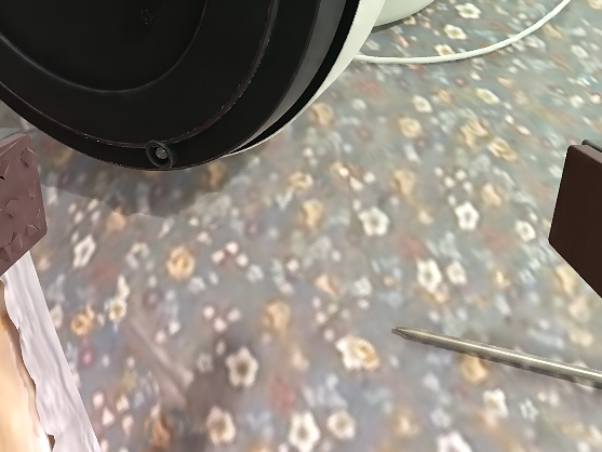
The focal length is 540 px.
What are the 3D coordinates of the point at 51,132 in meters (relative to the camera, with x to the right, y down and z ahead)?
(-0.104, -0.039, 0.225)

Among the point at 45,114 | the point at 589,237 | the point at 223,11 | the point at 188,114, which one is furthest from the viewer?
the point at 45,114

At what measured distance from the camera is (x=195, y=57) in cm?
16.8

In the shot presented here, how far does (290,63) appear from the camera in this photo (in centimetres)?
15.7

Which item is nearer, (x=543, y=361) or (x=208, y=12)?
(x=208, y=12)

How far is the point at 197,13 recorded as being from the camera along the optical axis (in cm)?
16.2

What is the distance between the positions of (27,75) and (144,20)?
0.07 m

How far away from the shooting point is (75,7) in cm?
18.1

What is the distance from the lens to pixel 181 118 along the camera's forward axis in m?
0.19

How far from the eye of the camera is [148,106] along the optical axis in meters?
0.19

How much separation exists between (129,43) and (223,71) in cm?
3.9

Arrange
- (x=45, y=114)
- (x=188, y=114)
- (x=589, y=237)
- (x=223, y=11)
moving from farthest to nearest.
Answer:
(x=45, y=114), (x=188, y=114), (x=223, y=11), (x=589, y=237)

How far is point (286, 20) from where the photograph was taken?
0.15 metres

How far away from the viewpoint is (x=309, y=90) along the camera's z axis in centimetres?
18.2

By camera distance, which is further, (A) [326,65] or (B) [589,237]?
(A) [326,65]

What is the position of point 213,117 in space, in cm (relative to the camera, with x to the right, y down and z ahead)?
(-2.9, -3.6, 17.9)

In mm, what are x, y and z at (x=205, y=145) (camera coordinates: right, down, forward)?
(-34, -29, 191)

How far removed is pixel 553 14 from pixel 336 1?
22.2 cm

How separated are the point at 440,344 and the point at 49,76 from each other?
0.18 meters

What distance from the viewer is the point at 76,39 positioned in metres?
0.19

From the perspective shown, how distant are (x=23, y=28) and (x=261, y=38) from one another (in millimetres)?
103

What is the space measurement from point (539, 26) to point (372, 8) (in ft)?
0.60

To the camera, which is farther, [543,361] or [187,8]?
[543,361]
